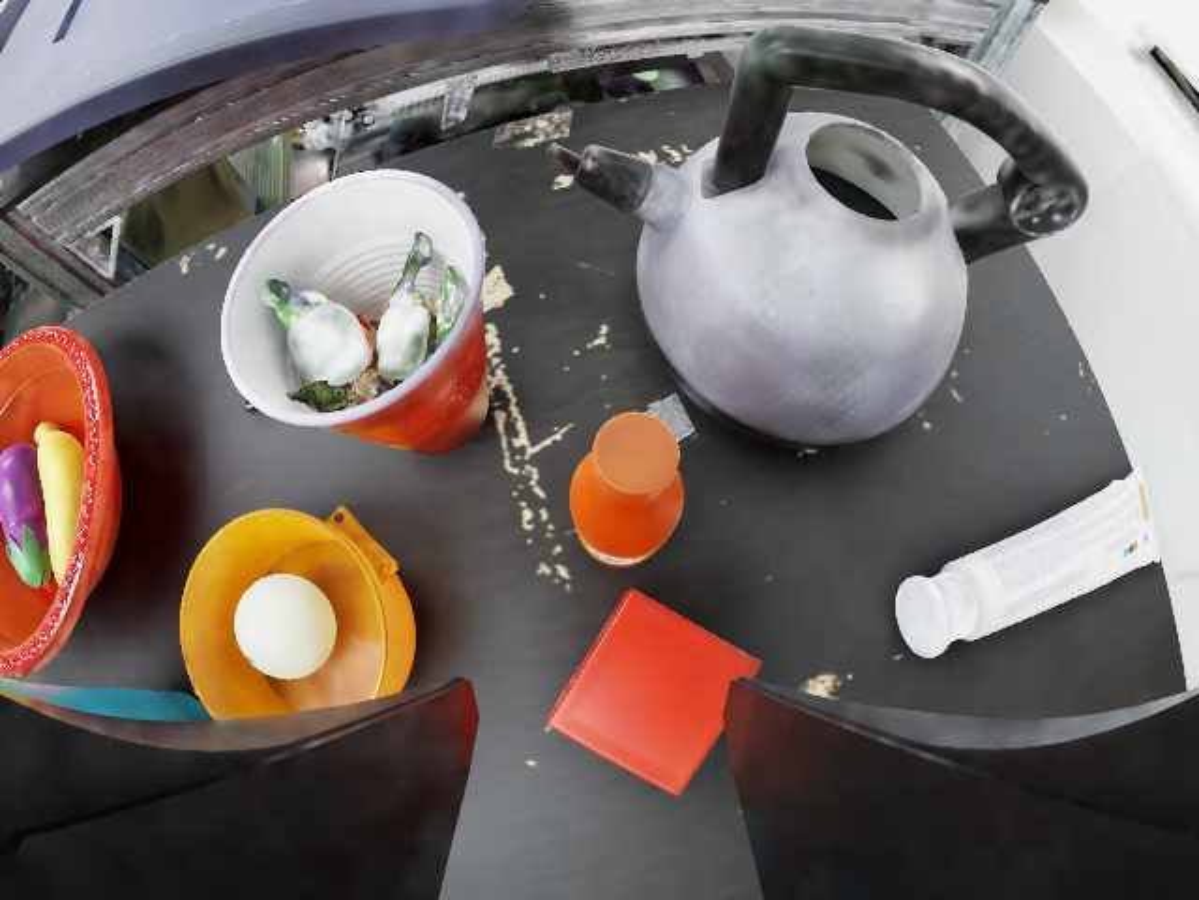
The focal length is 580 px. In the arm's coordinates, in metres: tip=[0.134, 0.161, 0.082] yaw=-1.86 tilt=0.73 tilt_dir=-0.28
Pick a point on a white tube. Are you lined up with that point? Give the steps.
White tube: pixel (1106, 524)
Spot straight below the gripper: (601, 662)
Offset right in the image ≈ 0.233 m
Offset up in the image ≈ 0.036 m
Image right, in the arm's axes = (cos(yaw), sin(yaw)) = (cos(-1.86), sin(-1.86)) = (-0.285, -0.958)
Image up, in the arm's axes = (-sin(yaw), cos(yaw)) = (0.958, -0.285)
Move = offset right × image right + offset up × image up = 0.233 × (-0.285, -0.958) + 0.036 × (0.958, -0.285) = (-0.032, -0.233) m
Target = tip + move = (0.134, 0.161) + (-0.032, -0.233) = (0.102, -0.072) m
Length of the move = √((-0.032)² + (-0.233)²) = 0.235 m
Lined up (within 0.02 m)? 0.235 ≥ 0.02, so no
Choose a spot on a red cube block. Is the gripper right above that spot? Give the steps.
Red cube block: pixel (666, 687)
Spot straight below the gripper: (601, 662)
Offset right in the image ≈ 0.019 m
Offset up in the image ≈ -0.008 m
Image right, in the arm's axes = (cos(yaw), sin(yaw)) = (cos(-1.86), sin(-1.86)) = (-0.285, -0.958)
Image up, in the arm's axes = (-sin(yaw), cos(yaw)) = (0.958, -0.285)
Move = offset right × image right + offset up × image up = 0.019 × (-0.285, -0.958) + (-0.008) × (0.958, -0.285) = (-0.013, -0.016) m
Target = tip + move = (0.134, 0.161) + (-0.013, -0.016) = (0.121, 0.145) m
Length of the move = √((-0.013)² + (-0.016)²) = 0.021 m
Lined up (within 0.02 m)? 0.021 ≥ 0.02, so no
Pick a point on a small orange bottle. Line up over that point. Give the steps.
Small orange bottle: pixel (598, 524)
Spot straight below the gripper: (601, 662)
Offset right in the image ≈ -0.001 m
Offset up in the image ≈ 0.038 m
Image right, in the arm's axes = (cos(yaw), sin(yaw)) = (cos(-1.86), sin(-1.86)) = (-0.285, -0.958)
Image up, in the arm's axes = (-sin(yaw), cos(yaw)) = (0.958, -0.285)
Move = offset right × image right + offset up × image up = -0.001 × (-0.285, -0.958) + 0.038 × (0.958, -0.285) = (0.037, -0.010) m
Target = tip + move = (0.134, 0.161) + (0.037, -0.010) = (0.171, 0.151) m
Length of the move = √(0.037² + (-0.010)²) = 0.038 m
Already lined up (within 0.02 m)? 0.038 ≥ 0.02, so no
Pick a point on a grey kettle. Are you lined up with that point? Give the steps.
Grey kettle: pixel (740, 255)
Spot straight below the gripper: (601, 662)
Offset right in the image ≈ 0.043 m
Offset up in the image ≈ 0.120 m
Image right, in the arm's axes = (cos(yaw), sin(yaw)) = (cos(-1.86), sin(-1.86)) = (-0.285, -0.958)
Image up, in the arm's axes = (-sin(yaw), cos(yaw)) = (0.958, -0.285)
Move = offset right × image right + offset up × image up = 0.043 × (-0.285, -0.958) + 0.120 × (0.958, -0.285) = (0.103, -0.075) m
Target = tip + move = (0.134, 0.161) + (0.103, -0.075) = (0.237, 0.086) m
Length of the move = √(0.103² + (-0.075)²) = 0.127 m
Lined up (within 0.02 m)? 0.127 ≥ 0.02, so no
